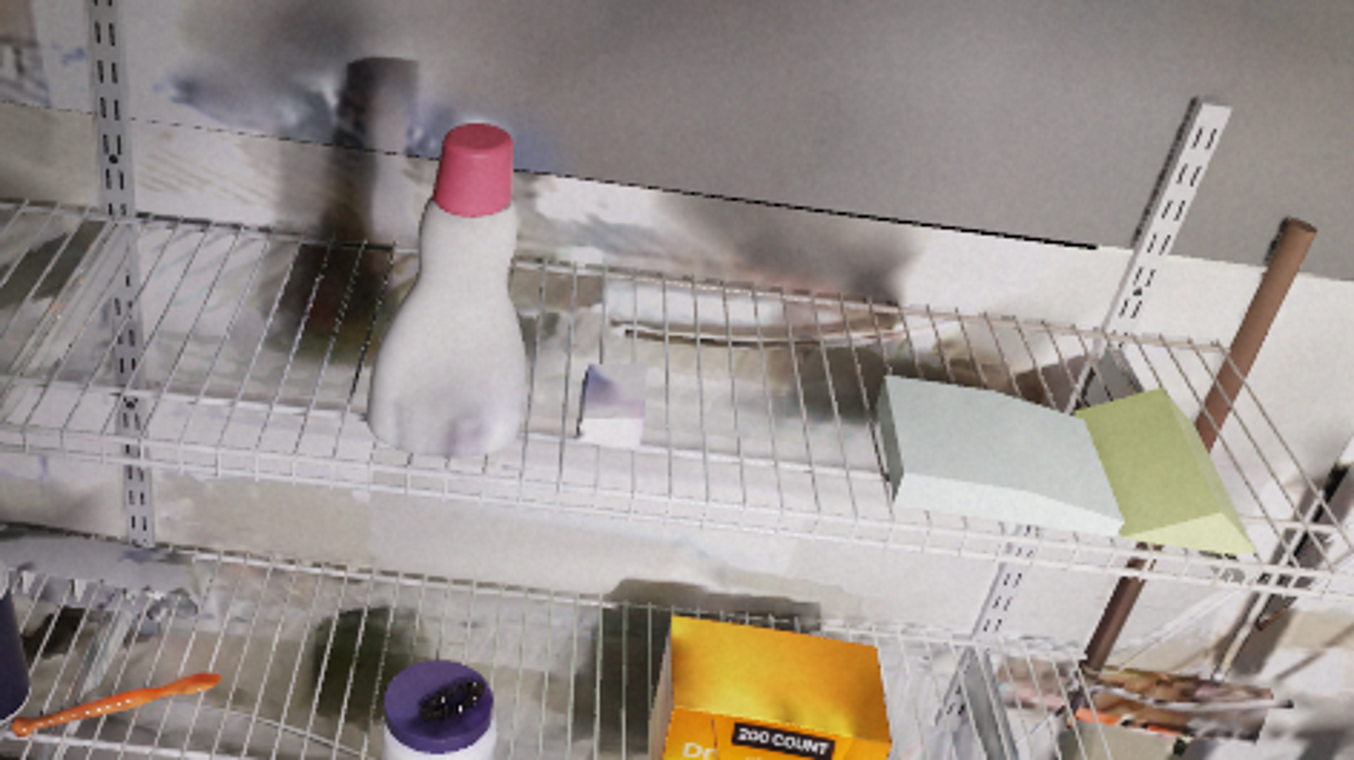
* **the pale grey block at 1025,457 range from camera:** 97.3 cm
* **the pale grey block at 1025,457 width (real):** 15.8 cm
